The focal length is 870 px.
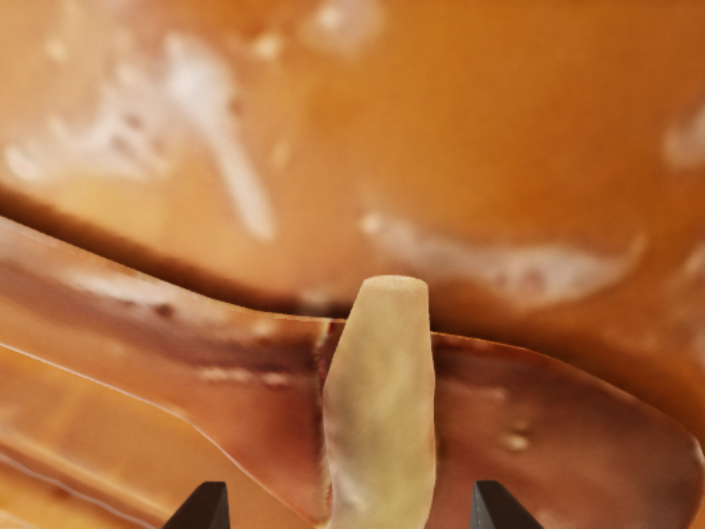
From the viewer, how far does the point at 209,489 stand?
4.01 inches

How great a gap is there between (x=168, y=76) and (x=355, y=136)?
21mm

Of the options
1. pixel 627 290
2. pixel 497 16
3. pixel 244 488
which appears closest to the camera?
pixel 497 16

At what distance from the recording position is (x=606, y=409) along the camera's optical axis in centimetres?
11.3

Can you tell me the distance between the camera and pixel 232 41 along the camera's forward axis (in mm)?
90

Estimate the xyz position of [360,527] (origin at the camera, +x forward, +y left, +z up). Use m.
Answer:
(0.113, -0.001, -0.034)

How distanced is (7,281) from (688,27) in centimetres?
7.8

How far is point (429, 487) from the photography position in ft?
0.369

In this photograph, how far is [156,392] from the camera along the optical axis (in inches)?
4.30

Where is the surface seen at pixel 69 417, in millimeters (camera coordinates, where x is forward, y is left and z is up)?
(122, 40, -21)

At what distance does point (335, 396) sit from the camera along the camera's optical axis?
100 mm

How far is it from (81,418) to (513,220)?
66 mm

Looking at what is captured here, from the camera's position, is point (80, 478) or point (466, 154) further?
point (80, 478)

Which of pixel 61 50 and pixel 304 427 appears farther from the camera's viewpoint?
pixel 304 427

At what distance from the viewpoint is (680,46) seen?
90mm

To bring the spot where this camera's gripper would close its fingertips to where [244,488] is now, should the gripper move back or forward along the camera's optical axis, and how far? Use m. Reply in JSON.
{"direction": "forward", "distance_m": 0.021}

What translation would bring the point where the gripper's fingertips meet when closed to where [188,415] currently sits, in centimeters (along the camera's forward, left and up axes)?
(0.3, 2.1, 1.3)

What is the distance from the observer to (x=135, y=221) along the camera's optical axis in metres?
0.103

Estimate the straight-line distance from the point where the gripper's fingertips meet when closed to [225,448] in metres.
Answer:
0.020

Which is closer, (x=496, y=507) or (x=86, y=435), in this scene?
(x=496, y=507)

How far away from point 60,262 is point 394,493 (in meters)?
0.049

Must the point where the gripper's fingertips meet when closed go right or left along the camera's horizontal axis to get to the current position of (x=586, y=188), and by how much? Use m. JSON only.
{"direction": "right", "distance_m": 0.027}

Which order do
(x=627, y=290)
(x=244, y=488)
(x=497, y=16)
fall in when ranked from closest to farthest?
(x=497, y=16), (x=627, y=290), (x=244, y=488)

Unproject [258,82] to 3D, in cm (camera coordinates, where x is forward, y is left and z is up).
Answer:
(9.2, 1.0, 1.9)

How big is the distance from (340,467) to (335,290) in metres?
0.022

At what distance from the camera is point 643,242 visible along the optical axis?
10.5 cm

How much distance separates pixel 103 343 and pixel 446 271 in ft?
0.139
